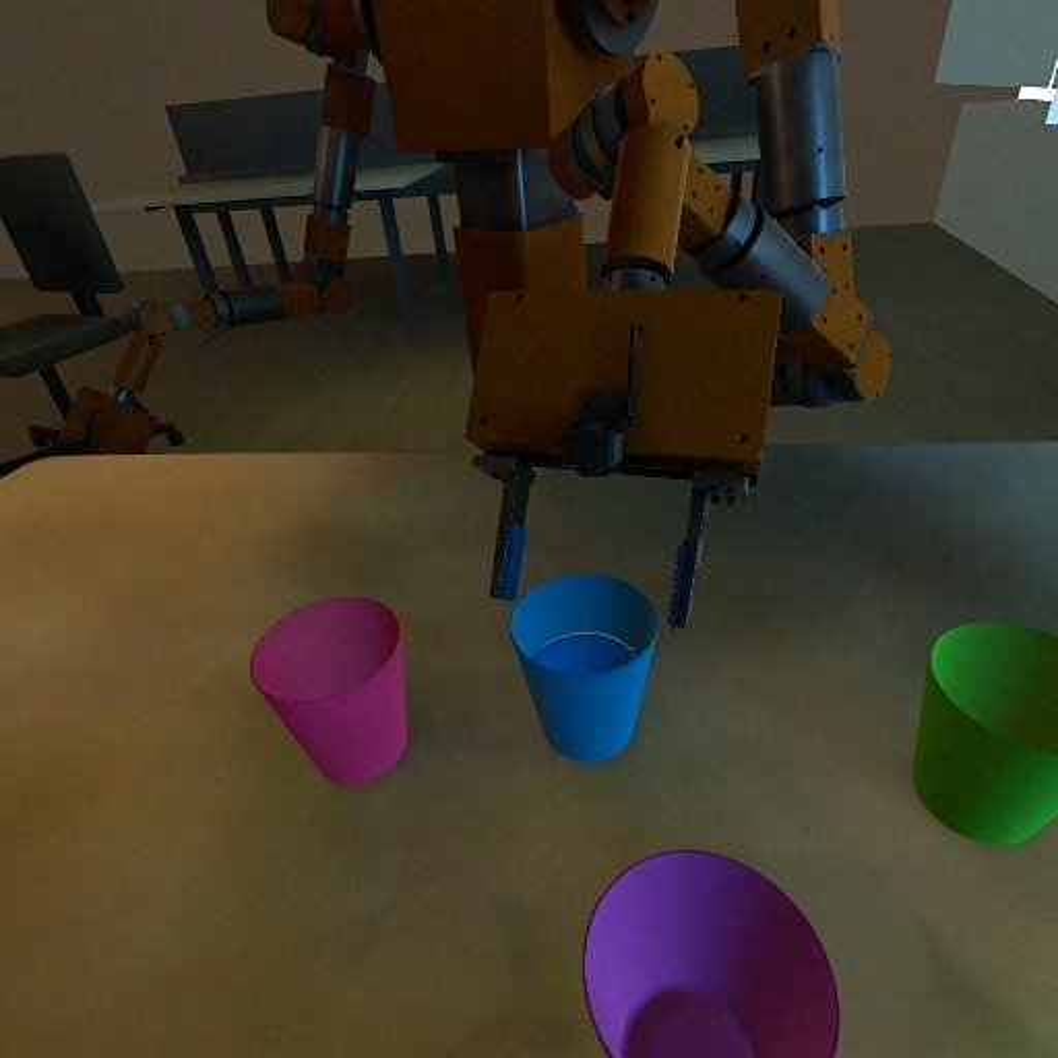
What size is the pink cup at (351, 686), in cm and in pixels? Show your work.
Actual span ≈ 10.0 cm
Opposite edges: (295, 611), (402, 753)
Span in the image = √((402 - 295)² + (753 - 611)²) = 178 px
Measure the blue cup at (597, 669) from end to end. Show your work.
Actual span ≈ 9.9 cm
Opposite edges: (566, 574), (623, 745)
Span in the image = √((623 - 566)² + (745 - 574)²) = 180 px
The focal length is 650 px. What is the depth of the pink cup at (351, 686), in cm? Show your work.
Distance from the camera = focal length · actual span / span in the image = 650 · 10.0 / 178 = 36.5 cm
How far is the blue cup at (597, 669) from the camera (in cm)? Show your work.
Distance from the camera = focal length · actual span / span in the image = 650 · 9.9 / 180 = 35.8 cm
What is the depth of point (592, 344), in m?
0.346
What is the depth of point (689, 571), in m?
0.323
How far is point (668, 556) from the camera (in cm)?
50.5
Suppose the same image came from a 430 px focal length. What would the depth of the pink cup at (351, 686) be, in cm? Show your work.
Distance from the camera = focal length · actual span / span in the image = 430 · 10.0 / 178 = 24.2 cm
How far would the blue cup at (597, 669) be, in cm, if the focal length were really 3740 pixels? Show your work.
Distance from the camera = focal length · actual span / span in the image = 3740 · 9.9 / 180 = 205.7 cm
